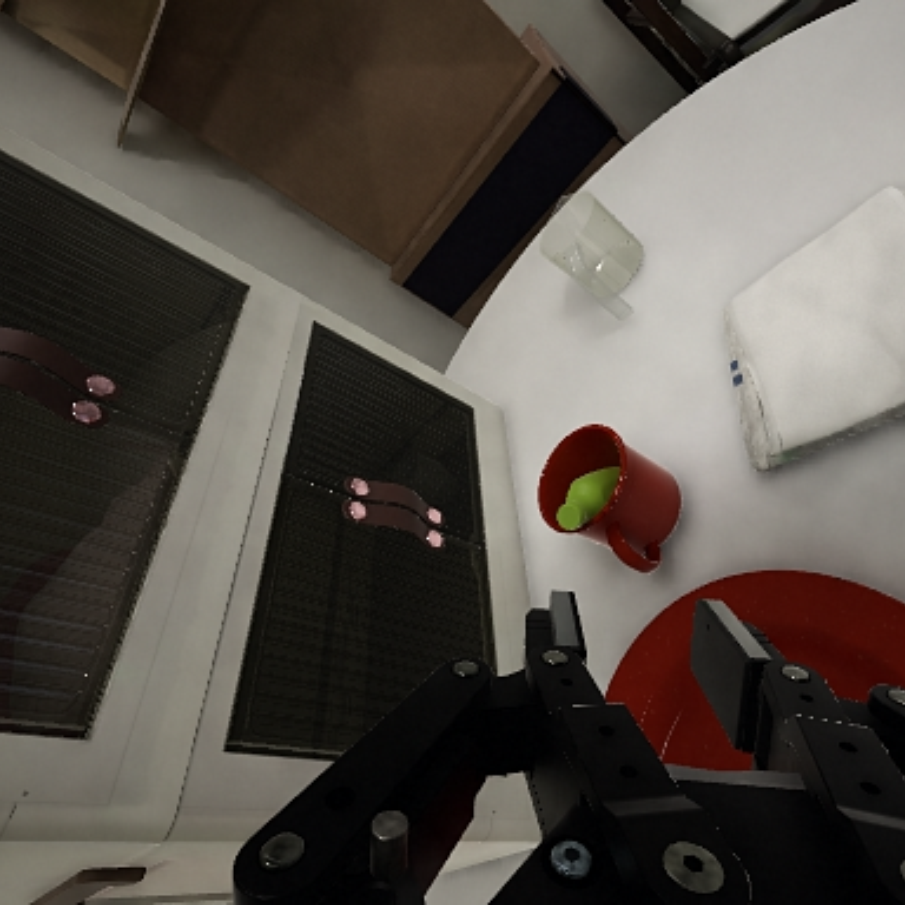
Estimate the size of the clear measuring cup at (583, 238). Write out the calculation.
Real size ~ 11.7 cm
Opposite edges: (552, 212), (631, 278)
Size in pixels = sqrt((631 - 552)**2 + (278 - 212)**2) = 103 px
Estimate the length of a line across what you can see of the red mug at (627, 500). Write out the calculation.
Real size ~ 11.2 cm
Opposite edges: (547, 462), (675, 524)
Size in pixels = sqrt((675 - 547)**2 + (524 - 462)**2) = 142 px
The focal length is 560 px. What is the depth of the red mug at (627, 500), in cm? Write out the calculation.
Distance = focal length * real size / size in pixels = 560 * 11.2 / 142 = 44.2 cm
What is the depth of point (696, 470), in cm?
45.1
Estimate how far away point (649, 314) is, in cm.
56.8
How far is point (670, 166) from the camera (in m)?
0.64
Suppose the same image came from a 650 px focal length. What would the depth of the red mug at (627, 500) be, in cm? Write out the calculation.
Distance = focal length * real size / size in pixels = 650 * 11.2 / 142 = 51.3 cm
